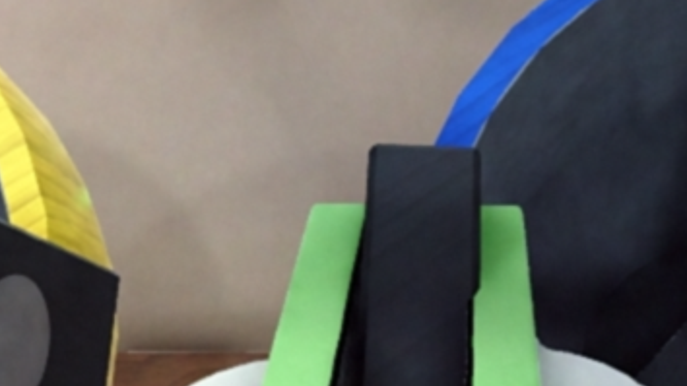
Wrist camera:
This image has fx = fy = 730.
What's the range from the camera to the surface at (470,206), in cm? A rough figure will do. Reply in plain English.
In camera coordinates, the surface at (470,206) has a depth of 8 cm.
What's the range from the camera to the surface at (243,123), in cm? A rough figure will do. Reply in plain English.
Along the camera's viewing axis, the surface at (243,123) is 29 cm out.
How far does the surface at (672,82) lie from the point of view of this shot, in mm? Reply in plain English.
Along the camera's viewing axis, the surface at (672,82) is 151 mm out.
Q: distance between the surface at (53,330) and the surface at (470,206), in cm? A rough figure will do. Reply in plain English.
The surface at (53,330) and the surface at (470,206) sit about 8 cm from each other.
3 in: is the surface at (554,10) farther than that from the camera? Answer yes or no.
yes
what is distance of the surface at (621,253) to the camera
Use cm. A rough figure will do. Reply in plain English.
The surface at (621,253) appears at a camera distance of 17 cm.
